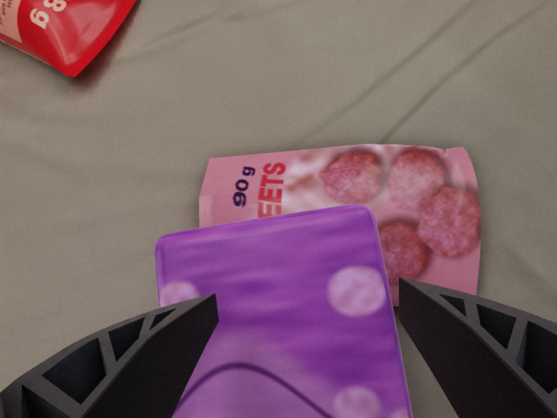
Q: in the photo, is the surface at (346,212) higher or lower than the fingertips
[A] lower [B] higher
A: B
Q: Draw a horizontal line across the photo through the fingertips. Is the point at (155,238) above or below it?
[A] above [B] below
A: A
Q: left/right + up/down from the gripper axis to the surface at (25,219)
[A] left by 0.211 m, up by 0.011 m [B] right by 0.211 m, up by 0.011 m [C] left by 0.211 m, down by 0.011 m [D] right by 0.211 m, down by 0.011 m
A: C
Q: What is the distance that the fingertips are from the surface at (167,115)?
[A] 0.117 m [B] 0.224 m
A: B
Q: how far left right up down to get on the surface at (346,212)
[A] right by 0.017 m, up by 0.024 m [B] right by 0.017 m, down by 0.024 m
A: A
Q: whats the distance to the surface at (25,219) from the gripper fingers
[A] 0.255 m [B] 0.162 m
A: A
